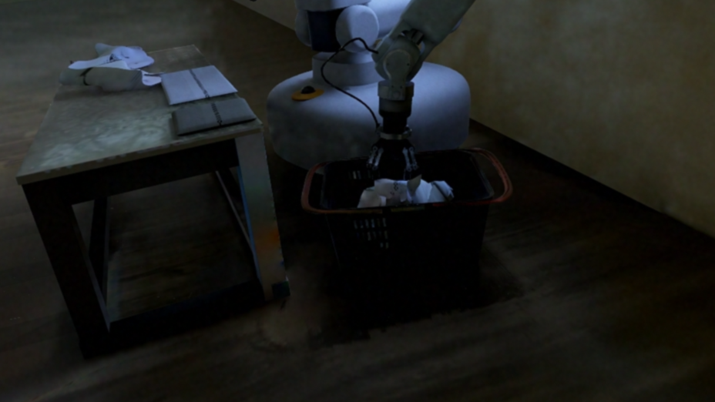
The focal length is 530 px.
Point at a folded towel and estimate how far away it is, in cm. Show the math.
Location: (188, 123)
Endpoints: (173, 124), (250, 109)
Span in pixels = sqrt((250 - 173)**2 + (124 - 109)**2) = 78 px
True span ~ 14.3 cm
Distance = focal length * true span / span in pixels = 530 * 14.3 / 78 = 97.2 cm
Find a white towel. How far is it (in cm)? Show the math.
Location: (214, 82)
Endpoints: (164, 90), (225, 78)
Span in pixels = sqrt((225 - 164)**2 + (90 - 78)**2) = 62 px
True span ~ 14.4 cm
Distance = focal length * true span / span in pixels = 530 * 14.4 / 62 = 123.1 cm
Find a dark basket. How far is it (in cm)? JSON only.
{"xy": [441, 242], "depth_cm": 121.2}
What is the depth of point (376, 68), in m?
1.075
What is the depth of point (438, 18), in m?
1.024
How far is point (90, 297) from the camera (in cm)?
95.5
